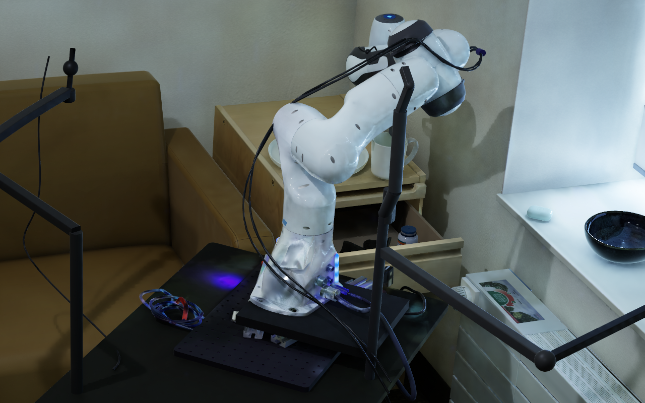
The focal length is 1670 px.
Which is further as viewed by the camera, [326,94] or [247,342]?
[326,94]

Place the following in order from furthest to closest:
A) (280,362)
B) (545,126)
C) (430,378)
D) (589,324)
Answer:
(430,378) > (545,126) > (589,324) > (280,362)

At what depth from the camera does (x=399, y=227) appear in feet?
14.390

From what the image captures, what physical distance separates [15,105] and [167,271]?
1.900ft

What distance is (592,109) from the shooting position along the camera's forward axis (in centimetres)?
414.8

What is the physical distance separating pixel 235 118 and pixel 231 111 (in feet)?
0.168

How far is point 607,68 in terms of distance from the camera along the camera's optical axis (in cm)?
410.9

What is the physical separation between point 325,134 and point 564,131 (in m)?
0.966

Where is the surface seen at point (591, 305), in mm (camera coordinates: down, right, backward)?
(237, 616, -3813)

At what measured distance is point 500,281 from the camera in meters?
4.092

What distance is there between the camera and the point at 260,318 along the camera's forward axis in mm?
3466

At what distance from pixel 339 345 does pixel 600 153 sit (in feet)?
3.730

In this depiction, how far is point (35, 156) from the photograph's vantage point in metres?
4.316

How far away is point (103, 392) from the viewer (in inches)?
129.61

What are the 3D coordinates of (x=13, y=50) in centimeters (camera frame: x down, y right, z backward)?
(-41.1, -83.8, -452.4)

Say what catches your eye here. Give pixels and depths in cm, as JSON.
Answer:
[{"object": "dark blue bowl", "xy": [628, 243], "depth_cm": 393.8}]

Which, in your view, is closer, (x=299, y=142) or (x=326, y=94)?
(x=299, y=142)

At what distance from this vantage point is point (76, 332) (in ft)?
10.545
